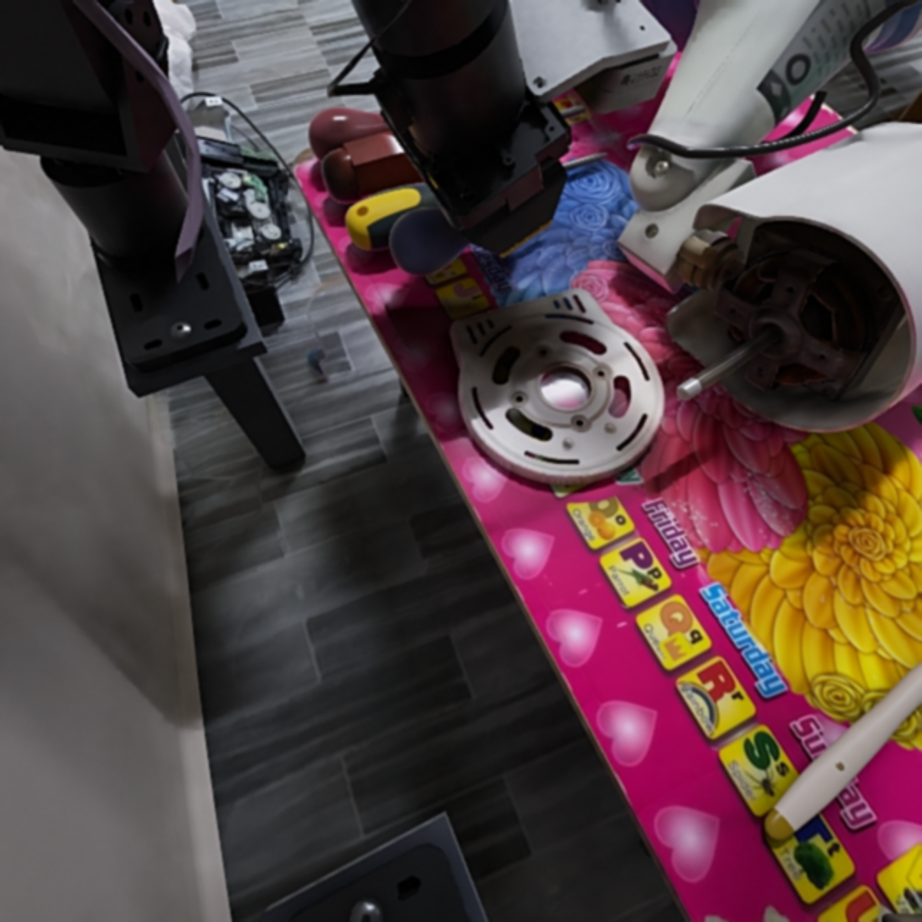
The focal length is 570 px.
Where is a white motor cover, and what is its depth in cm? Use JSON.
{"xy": [598, 454], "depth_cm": 30.7}
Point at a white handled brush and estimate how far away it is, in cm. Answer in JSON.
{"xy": [873, 728], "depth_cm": 25.1}
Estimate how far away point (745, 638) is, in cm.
27.6
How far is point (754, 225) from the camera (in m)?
0.329
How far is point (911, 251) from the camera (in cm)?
23.5
